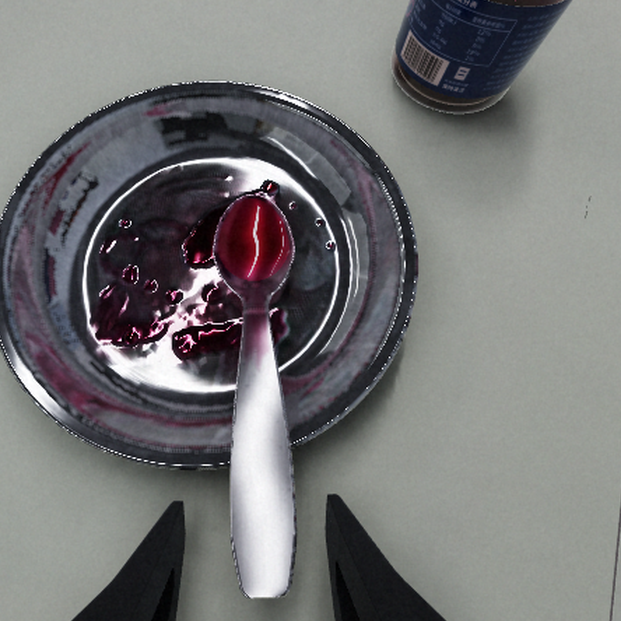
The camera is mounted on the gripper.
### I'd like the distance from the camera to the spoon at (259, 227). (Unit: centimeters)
15.9 centimeters

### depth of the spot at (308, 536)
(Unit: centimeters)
13.7 centimeters

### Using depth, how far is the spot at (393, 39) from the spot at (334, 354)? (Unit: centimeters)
17.2 centimeters

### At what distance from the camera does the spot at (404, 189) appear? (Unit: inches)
7.1 inches

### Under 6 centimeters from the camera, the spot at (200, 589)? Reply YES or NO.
NO

